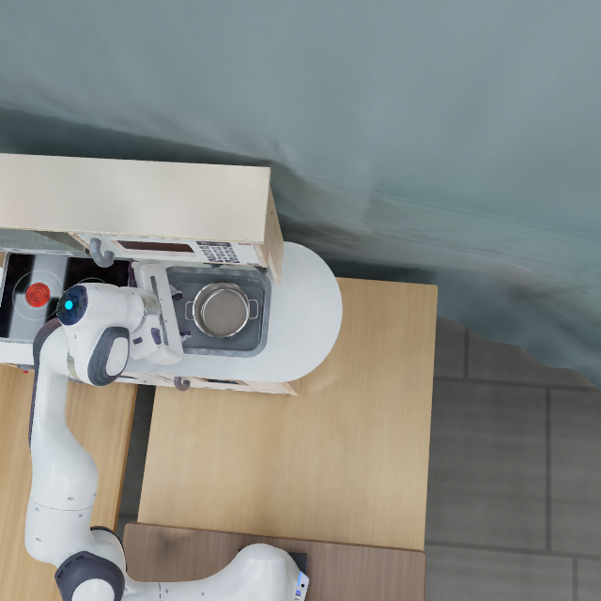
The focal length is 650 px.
Question: Estimate the camera's range to the silver metal pot seen at (x=222, y=302).
(A) 0.1 m
(B) 1.4 m
(C) 0.7 m
(D) 0.3 m
Answer: B

Question: Which one is more distant from the lens: point (x=531, y=437) or the microwave door seen at (x=143, y=248)?
(A) point (x=531, y=437)
(B) the microwave door seen at (x=143, y=248)
Answer: A

Question: point (x=458, y=208) further than 0.6 m from cam
(A) No
(B) Yes
Answer: B

